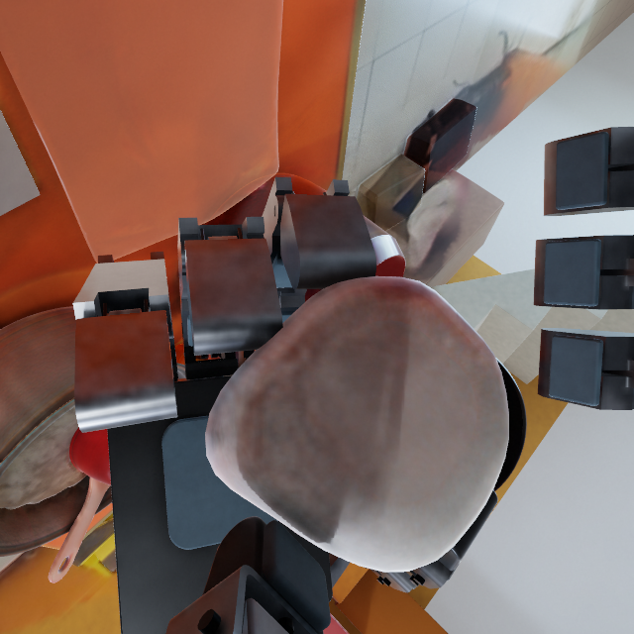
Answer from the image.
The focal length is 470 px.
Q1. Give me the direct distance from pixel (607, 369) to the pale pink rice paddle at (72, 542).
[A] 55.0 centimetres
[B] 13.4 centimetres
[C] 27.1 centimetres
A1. [A]

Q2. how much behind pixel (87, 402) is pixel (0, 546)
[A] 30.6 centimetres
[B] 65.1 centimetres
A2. [A]

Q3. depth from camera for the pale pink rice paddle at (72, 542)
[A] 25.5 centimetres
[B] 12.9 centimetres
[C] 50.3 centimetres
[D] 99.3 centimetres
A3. [C]

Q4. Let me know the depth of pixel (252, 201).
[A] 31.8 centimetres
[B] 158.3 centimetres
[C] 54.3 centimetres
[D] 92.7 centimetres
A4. [C]

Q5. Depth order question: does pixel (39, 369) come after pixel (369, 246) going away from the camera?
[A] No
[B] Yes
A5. [B]

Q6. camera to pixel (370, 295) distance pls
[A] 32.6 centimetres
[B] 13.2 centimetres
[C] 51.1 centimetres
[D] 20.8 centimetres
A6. [B]

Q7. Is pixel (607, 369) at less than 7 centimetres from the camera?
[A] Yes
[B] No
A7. [B]

